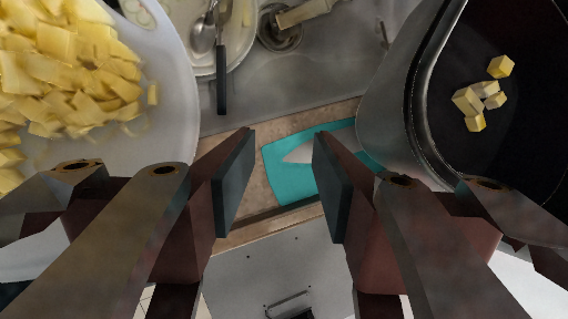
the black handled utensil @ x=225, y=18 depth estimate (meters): 0.312
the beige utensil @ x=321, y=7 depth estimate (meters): 0.371
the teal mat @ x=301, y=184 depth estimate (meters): 0.258
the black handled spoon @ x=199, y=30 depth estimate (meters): 0.316
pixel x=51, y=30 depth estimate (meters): 0.158
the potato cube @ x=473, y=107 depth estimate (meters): 0.238
